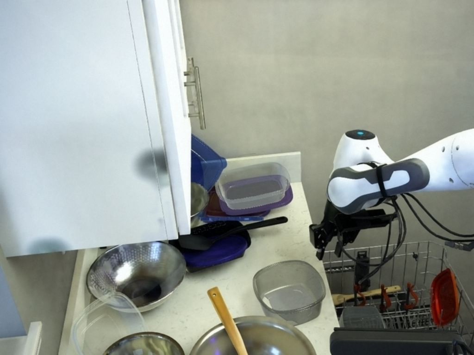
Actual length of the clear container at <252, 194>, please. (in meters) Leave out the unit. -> 0.22
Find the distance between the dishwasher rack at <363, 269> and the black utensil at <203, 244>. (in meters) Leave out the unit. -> 0.62
